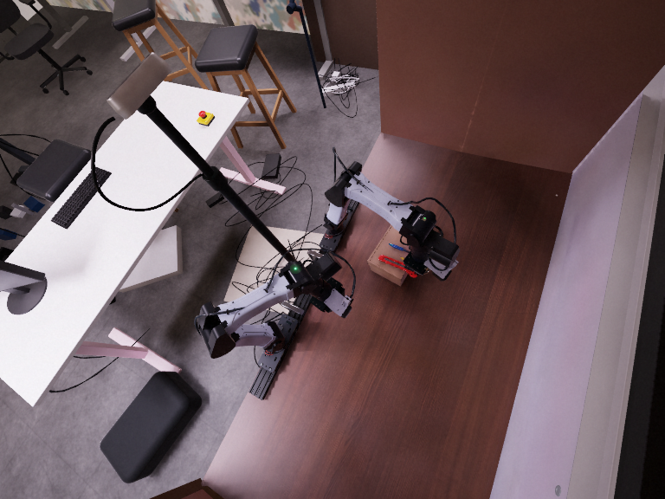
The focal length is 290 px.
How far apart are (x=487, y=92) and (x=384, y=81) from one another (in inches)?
14.91

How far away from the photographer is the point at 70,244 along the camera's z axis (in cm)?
143.9

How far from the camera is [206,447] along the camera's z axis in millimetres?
1704

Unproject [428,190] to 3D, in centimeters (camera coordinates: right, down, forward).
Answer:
(40.7, -25.2, 124.9)

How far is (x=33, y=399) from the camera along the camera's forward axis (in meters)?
1.154

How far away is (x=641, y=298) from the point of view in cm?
61.9

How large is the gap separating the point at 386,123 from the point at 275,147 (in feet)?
4.640

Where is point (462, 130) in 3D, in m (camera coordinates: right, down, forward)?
(0.528, -0.482, 1.189)

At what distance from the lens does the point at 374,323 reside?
107.7 cm

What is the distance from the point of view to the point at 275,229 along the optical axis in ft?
7.163

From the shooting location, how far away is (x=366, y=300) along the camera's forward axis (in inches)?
43.93

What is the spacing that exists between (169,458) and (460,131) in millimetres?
2314

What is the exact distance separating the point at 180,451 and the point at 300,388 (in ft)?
4.082

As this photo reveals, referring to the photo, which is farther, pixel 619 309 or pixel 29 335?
pixel 29 335

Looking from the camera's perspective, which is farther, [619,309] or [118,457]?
[118,457]

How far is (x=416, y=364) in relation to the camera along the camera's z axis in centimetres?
99.9

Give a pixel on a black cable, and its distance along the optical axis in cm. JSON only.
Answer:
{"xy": [192, 180], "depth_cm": 50.8}

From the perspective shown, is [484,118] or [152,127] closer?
[484,118]
